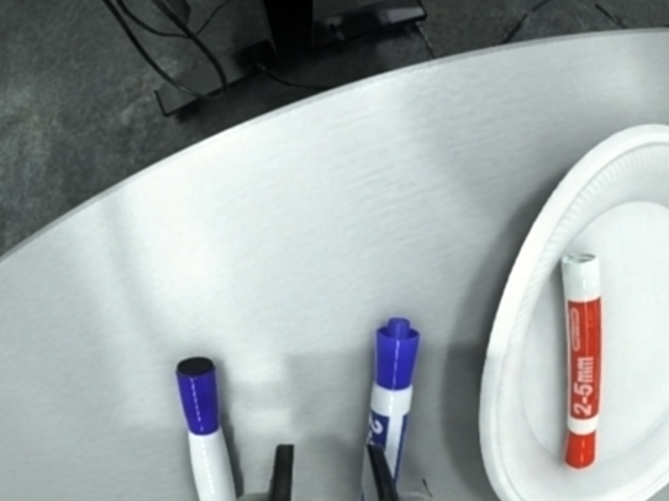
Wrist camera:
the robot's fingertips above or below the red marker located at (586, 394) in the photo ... below
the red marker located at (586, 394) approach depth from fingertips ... 0.014 m
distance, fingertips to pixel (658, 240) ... 0.204 m
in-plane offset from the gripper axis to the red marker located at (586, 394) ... 0.127 m right and 0.015 m up
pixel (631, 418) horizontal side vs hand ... right
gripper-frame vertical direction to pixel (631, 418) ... down
